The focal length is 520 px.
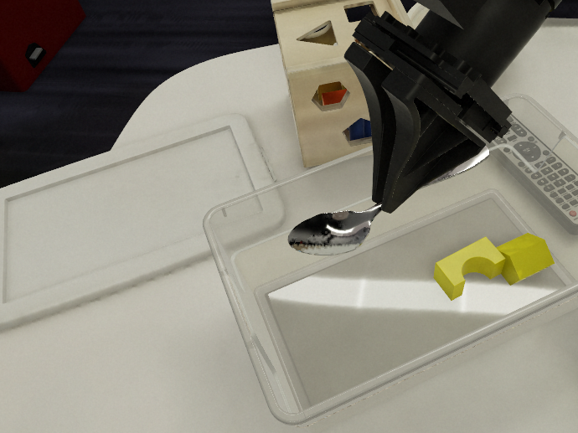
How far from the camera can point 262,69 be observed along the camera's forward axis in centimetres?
74.7

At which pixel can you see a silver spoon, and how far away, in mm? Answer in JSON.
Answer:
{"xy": [327, 234], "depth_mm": 360}

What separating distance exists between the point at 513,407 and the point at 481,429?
34 millimetres

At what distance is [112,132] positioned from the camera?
186.3cm

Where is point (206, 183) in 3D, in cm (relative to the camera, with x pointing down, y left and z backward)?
(-4.0, 9.7, -62.2)

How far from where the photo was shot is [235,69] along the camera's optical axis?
755mm

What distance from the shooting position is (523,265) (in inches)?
18.35

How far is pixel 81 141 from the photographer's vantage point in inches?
73.20

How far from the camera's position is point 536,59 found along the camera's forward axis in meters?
0.677

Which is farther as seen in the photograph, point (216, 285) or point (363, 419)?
point (216, 285)

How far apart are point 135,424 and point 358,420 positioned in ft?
0.643

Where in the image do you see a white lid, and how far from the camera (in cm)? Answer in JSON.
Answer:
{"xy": [116, 231], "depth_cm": 59.9}

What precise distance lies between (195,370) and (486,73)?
1.196ft

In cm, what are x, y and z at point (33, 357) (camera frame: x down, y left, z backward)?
(13.6, 24.9, -52.7)

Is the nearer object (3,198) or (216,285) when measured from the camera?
(216,285)

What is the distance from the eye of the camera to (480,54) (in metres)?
0.272

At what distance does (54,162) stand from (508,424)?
68.34 inches

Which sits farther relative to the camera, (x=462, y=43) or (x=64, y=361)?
(x=64, y=361)

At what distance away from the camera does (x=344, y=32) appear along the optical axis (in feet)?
1.820
